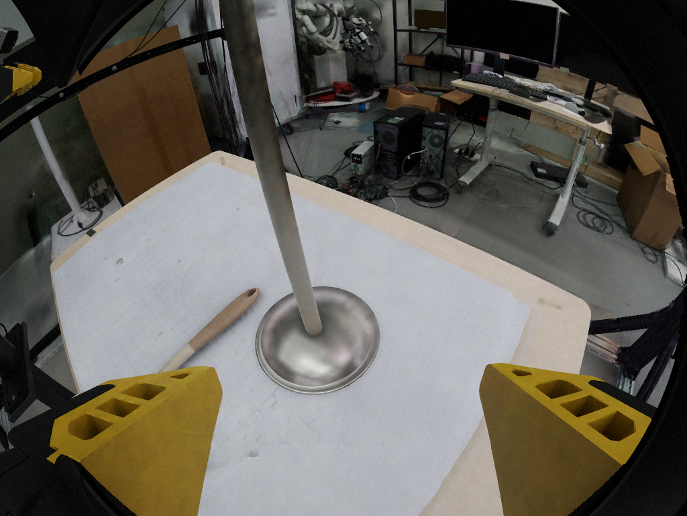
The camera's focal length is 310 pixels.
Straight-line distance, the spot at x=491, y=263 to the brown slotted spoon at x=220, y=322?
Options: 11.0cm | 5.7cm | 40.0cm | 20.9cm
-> 40.0cm
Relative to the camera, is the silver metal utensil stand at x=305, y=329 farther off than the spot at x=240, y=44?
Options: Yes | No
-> Yes
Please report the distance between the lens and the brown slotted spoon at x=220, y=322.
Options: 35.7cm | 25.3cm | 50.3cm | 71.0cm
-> 35.7cm
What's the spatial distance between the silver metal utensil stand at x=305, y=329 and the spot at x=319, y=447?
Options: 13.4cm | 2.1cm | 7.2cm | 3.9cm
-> 13.4cm
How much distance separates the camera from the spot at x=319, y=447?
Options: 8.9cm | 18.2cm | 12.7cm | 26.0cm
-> 26.0cm
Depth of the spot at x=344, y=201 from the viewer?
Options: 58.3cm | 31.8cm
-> 58.3cm
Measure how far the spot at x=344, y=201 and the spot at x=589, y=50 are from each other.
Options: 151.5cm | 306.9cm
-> 151.5cm
